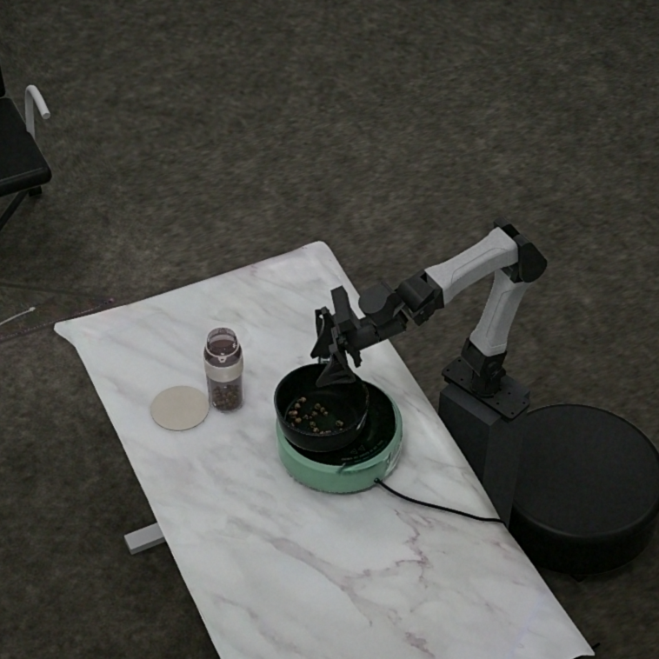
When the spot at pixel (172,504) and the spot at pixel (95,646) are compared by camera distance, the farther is the spot at pixel (95,646).
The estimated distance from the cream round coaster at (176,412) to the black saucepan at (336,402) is 0.4 m.
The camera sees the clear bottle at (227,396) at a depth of 2.9 m.
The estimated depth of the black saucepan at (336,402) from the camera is 2.8 m.
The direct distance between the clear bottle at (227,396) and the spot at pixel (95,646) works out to 0.9 m.
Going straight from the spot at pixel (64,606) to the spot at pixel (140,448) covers 0.8 m.
